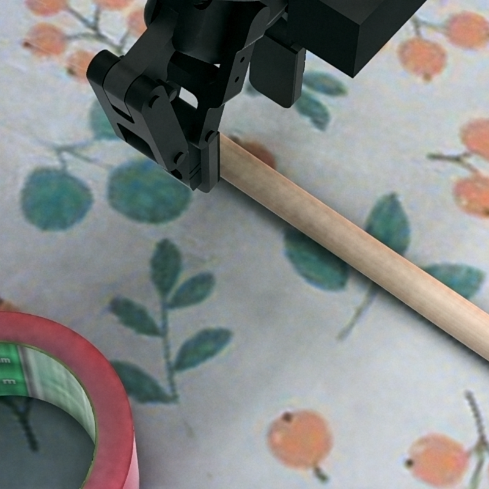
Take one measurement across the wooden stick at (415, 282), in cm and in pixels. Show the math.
Real span ≈ 1.5 cm
Edge pixels: (403, 301), (423, 271)
Span in the image = √((423 - 403)² + (301 - 271)²) = 36 px
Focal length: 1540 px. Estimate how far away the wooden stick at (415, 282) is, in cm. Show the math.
Distance = focal length × real span / span in the image = 1540 × 1.5 / 36 = 64.2 cm
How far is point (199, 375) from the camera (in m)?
0.605
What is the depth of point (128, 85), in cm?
50.8
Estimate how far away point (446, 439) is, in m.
0.597
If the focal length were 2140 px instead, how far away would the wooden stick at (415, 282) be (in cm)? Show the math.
Distance = focal length × real span / span in the image = 2140 × 1.5 / 36 = 89.2 cm
